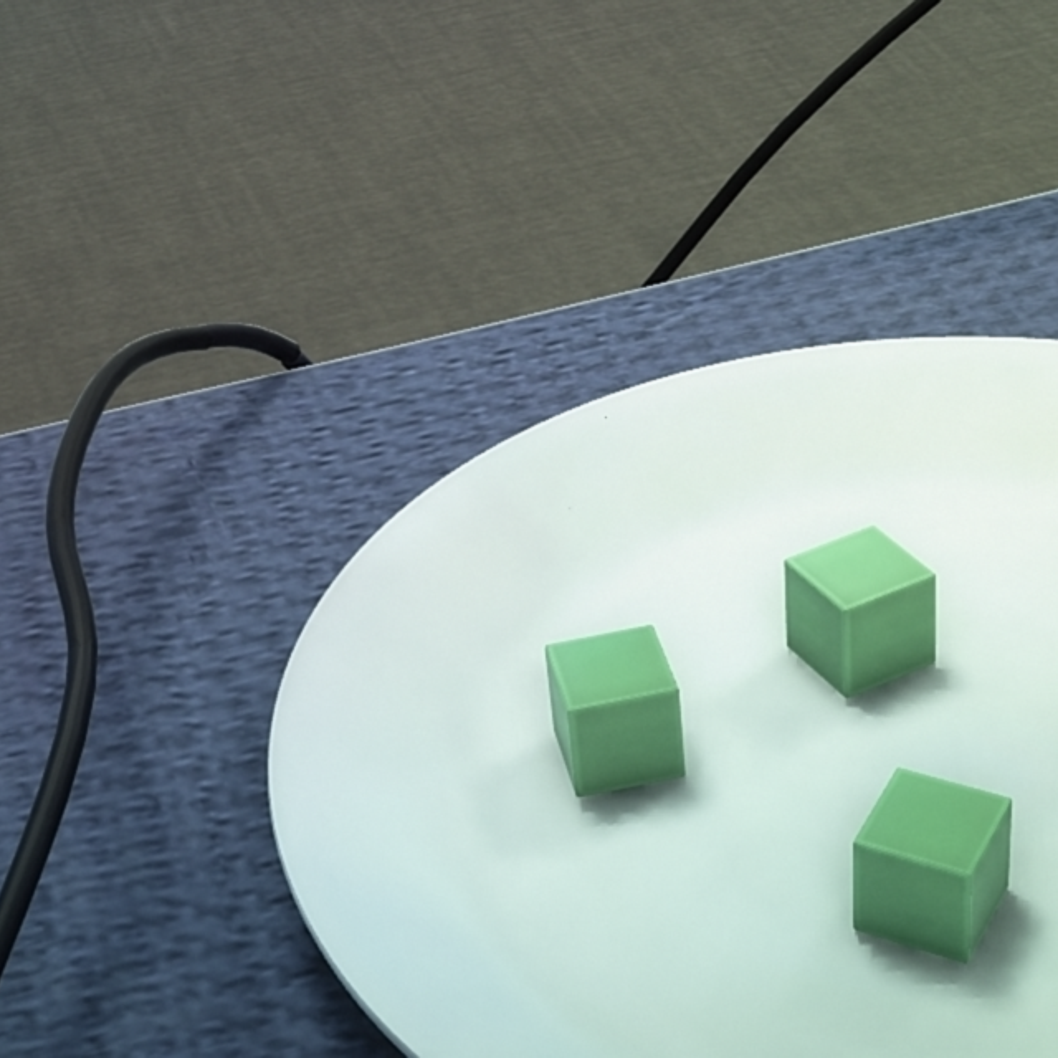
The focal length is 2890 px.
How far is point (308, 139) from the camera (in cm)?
230.4
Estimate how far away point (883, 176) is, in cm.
217.7
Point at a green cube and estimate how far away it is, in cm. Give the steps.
Location: (885, 630)
Opposite edges: (834, 540), (888, 680)
Apparent size = √((888 − 834)² + (680 − 540)²) = 150 px
True size ≈ 2.7 cm
Depth = focal length × true size / apparent size = 2890 × 2.7 / 150 = 52.0 cm
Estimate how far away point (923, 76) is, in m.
2.303
